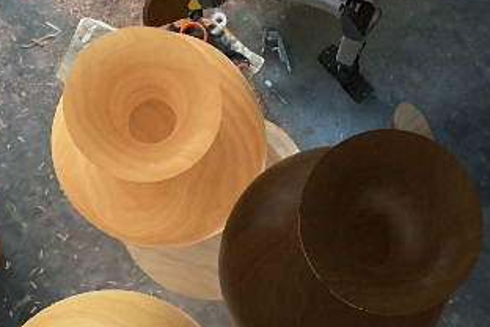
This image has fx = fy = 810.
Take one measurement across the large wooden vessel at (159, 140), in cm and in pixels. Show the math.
Actual size ≈ 47.8 cm
Edge pixels: (127, 241), (192, 36)
Size in the image = √((192 − 127)² + (241 − 36)²) = 215 px
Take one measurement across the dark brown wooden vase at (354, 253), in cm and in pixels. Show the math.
Actual size ≈ 49.4 cm
Edge pixels: (248, 186), (445, 310)
Size in the image = √((445 − 248)² + (310 − 186)²) = 233 px
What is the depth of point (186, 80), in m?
1.441
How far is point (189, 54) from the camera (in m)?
1.408
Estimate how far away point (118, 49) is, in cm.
140.1
